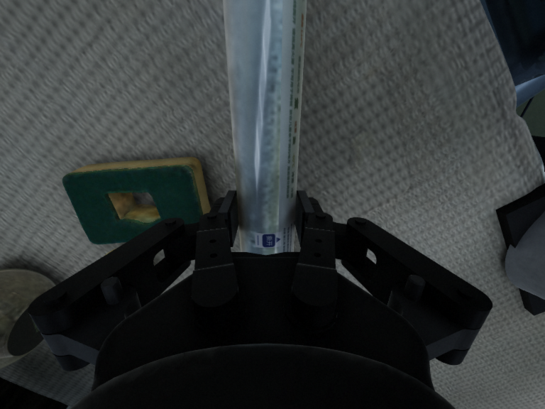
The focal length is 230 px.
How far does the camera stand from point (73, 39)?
0.563 ft

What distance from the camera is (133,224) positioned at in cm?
20.0

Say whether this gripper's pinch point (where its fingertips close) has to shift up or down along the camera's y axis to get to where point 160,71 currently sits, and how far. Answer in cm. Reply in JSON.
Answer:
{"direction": "up", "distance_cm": 10.8}

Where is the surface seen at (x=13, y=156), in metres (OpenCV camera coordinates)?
(-0.236, -0.044, 0.207)

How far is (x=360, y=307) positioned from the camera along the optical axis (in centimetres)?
6.5

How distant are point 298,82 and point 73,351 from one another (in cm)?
13.2

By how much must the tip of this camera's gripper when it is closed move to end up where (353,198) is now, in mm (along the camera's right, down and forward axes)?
(84, -8, 73)

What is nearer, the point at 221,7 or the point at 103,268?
the point at 103,268

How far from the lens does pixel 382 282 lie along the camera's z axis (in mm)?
92

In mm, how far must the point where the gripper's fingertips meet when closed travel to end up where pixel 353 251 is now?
65

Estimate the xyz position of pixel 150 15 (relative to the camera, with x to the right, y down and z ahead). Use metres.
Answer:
(-0.089, -0.138, 0.166)

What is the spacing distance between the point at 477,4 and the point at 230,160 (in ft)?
0.73

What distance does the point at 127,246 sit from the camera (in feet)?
0.29

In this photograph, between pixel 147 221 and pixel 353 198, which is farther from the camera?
pixel 353 198

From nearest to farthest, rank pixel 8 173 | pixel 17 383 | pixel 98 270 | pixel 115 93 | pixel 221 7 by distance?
pixel 98 270
pixel 221 7
pixel 115 93
pixel 8 173
pixel 17 383

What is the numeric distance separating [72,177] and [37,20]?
115 millimetres

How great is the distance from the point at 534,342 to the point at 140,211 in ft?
1.77

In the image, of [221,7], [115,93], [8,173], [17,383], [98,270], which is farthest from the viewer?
[17,383]

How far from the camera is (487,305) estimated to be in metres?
0.07

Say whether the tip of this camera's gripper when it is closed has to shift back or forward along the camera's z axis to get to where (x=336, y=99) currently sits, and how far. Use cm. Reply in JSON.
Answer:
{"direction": "forward", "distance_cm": 3.6}

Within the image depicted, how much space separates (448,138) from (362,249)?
0.17 metres

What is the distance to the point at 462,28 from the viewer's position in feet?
0.56

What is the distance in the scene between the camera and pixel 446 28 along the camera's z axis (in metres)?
0.17

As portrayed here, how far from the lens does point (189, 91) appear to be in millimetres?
188

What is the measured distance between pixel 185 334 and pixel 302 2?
132 millimetres

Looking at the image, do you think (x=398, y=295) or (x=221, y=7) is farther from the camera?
(x=221, y=7)

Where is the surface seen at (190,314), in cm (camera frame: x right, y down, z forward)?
(-2.3, 3.0, 6.3)
